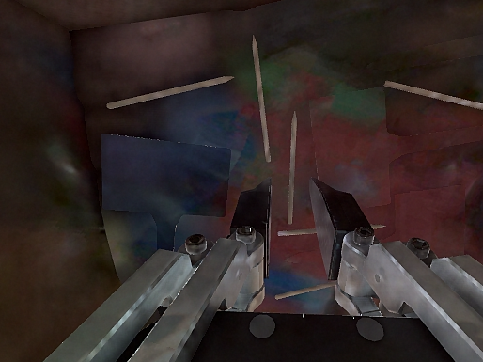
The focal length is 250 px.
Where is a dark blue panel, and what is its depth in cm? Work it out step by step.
Position in the image: (169, 179)
Opposite edges: (102, 188), (226, 202)
Size in the image = √((226 - 102)² + (202 - 188)²) = 125 px
True size ≈ 6.2 cm
Depth = focal length × true size / size in the image = 250 × 6.2 / 125 = 12.4 cm
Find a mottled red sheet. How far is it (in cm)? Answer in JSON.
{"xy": [360, 159], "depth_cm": 13.3}
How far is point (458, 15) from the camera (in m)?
0.121
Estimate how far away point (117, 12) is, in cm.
10.7
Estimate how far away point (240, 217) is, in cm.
8.2
